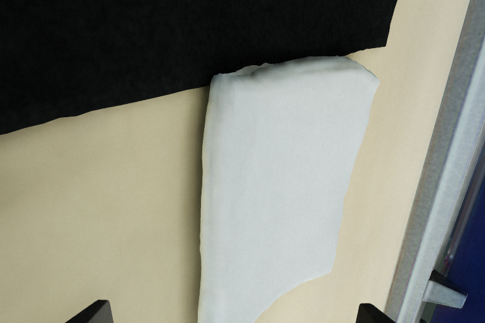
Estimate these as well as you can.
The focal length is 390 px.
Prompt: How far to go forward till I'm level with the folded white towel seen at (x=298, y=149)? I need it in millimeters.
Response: 132 millimeters

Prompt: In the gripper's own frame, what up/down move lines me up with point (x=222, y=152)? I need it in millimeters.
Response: 20 millimeters up

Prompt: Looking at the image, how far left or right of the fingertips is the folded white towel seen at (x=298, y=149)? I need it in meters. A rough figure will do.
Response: 0.03 meters to the right

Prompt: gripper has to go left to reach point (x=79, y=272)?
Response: yes

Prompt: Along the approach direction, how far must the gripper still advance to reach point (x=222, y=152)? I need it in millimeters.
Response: 71 millimeters

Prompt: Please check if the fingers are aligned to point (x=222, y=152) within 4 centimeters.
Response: yes

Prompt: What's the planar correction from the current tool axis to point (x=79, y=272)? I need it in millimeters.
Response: 57 millimeters to the left, then 12 millimeters down

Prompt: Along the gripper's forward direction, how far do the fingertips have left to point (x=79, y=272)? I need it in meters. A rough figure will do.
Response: 0.03 meters

